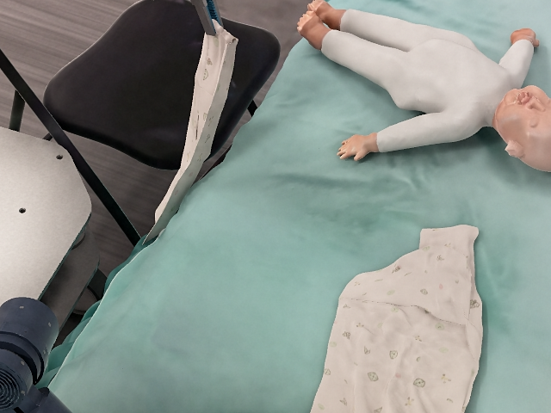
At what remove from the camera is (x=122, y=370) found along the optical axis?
4.490 ft

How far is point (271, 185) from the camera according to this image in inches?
62.15

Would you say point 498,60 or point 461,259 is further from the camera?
point 498,60

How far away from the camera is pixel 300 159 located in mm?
1619

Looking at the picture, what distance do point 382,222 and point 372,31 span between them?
1.201 ft

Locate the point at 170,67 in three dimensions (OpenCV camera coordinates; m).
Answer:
(-0.209, -0.276, 2.095)

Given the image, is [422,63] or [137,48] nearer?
[422,63]

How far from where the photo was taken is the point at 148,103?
203.0 cm

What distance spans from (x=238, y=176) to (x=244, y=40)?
63.1 cm

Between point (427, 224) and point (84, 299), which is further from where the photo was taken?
point (84, 299)

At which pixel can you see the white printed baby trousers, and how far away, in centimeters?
[213,62], 156.0 centimeters

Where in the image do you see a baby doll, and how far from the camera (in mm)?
[387, 44], 1724 mm

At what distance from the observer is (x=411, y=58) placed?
1648 millimetres

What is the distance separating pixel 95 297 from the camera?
2115 mm

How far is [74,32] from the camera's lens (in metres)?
2.79

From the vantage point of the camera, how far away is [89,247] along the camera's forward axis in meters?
2.01

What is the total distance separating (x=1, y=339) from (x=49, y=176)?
0.96 m

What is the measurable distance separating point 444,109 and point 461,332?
1.219 feet

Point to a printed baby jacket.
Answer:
(374, 365)

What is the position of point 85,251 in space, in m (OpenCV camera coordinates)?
(-0.360, 0.086, 1.999)
